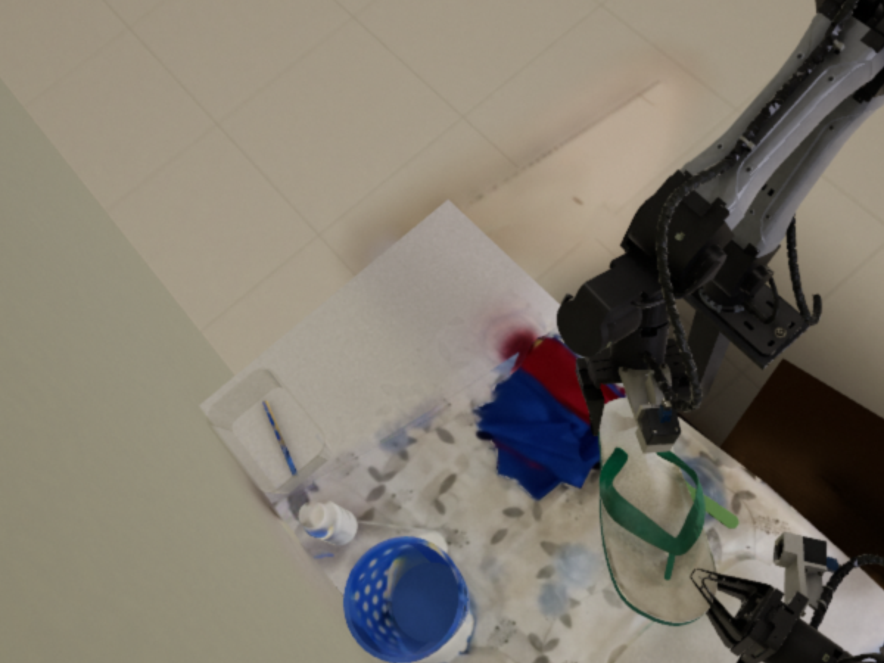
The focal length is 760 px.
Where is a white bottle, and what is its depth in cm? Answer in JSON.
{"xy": [326, 519], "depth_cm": 87.8}
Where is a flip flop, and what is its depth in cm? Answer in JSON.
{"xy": [632, 531], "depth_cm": 77.2}
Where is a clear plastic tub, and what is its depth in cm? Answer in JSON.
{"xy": [234, 397], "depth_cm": 100.3}
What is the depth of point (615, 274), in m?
0.690
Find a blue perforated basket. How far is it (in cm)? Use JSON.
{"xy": [404, 585], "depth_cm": 93.5}
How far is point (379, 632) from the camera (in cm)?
88.6
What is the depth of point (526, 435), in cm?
95.5
